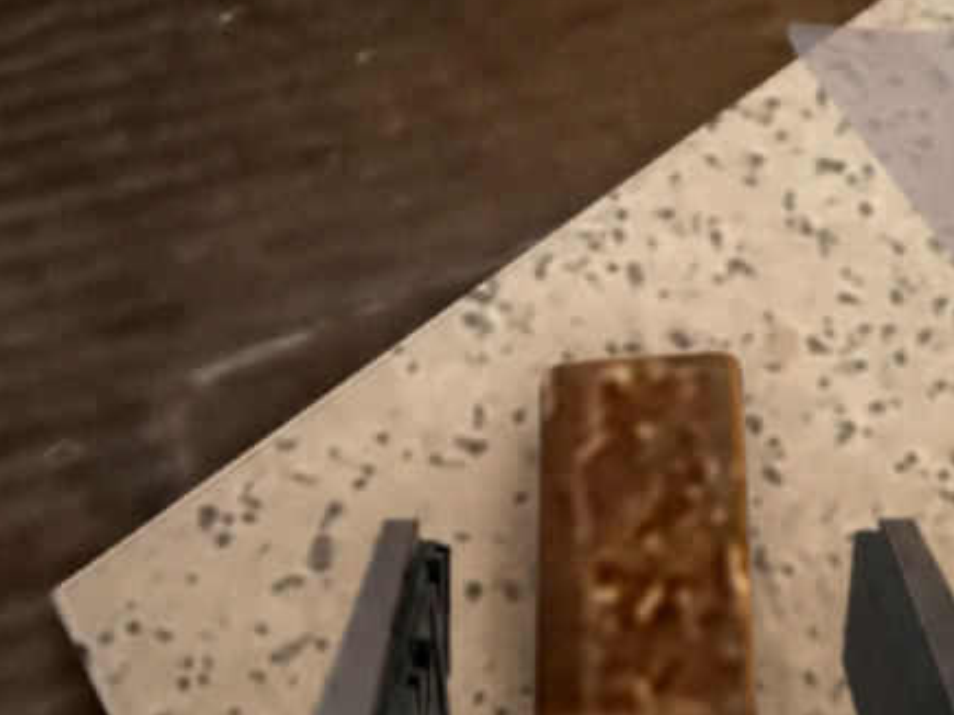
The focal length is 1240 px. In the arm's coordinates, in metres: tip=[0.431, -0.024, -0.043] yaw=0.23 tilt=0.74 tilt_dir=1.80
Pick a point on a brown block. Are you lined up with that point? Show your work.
Brown block: pixel (632, 555)
Where the gripper would land, going straight down: (639, 612)
Offset right in the picture: about 0.000 m
Offset up in the picture: about 0.007 m
Picture right, in the arm's axes = (cos(yaw), sin(yaw)) = (cos(0.23), sin(0.23)) = (0.974, 0.228)
Picture up, in the arm's axes = (-sin(yaw), cos(yaw)) = (-0.228, 0.974)
Move = offset right * picture right + offset up * picture up = 0.000 * (0.974, 0.228) + 0.007 * (-0.228, 0.974) = (-0.002, 0.007) m
New position = tip + move = (0.431, -0.024) + (-0.002, 0.007) = (0.429, -0.017) m
Distance to move = sqrt((-0.002)^2 + 0.007^2) = 0.007 m
Lined up (within 0.02 m)? 0.007 < 0.02, so yes
